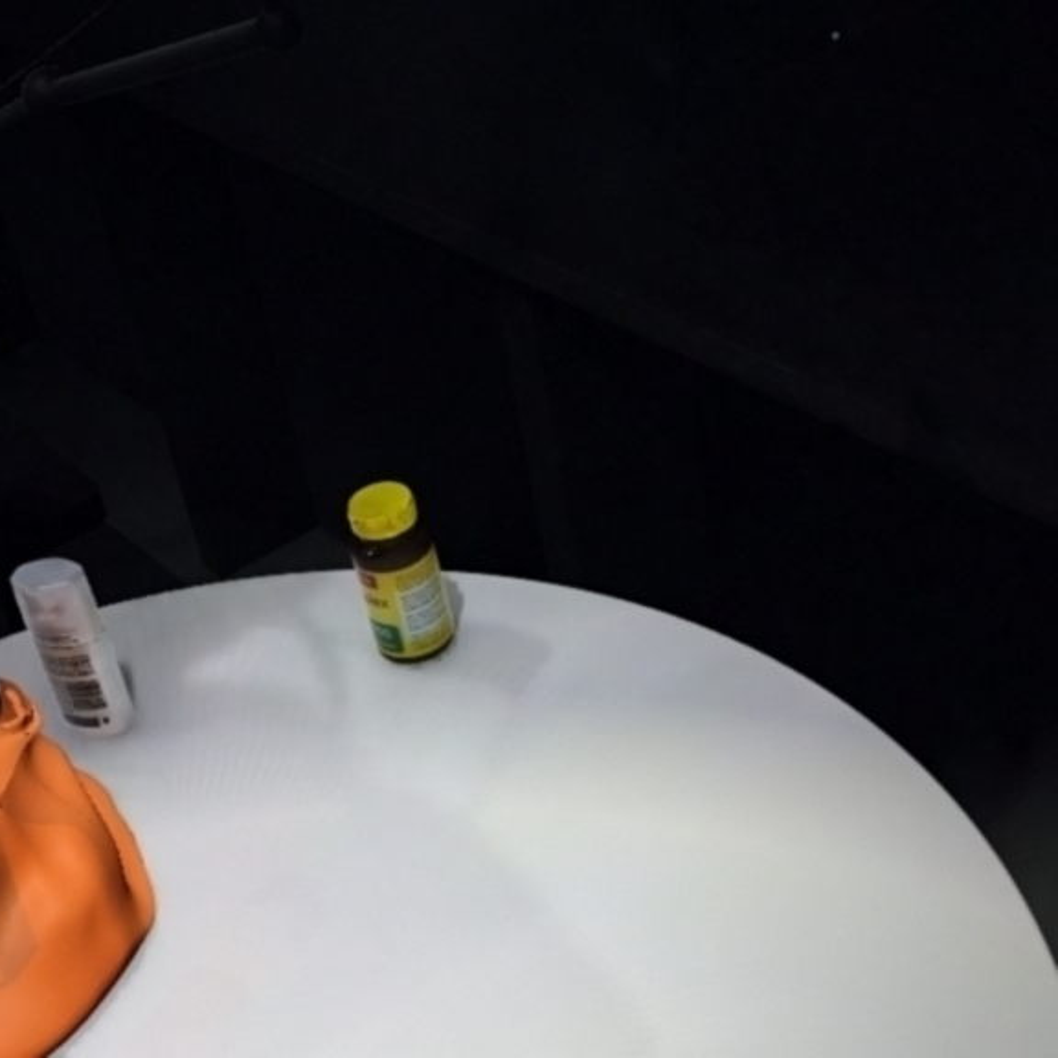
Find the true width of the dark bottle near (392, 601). 0.05 meters
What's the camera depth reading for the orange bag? 1.17 meters
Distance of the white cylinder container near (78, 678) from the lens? 1.32 meters
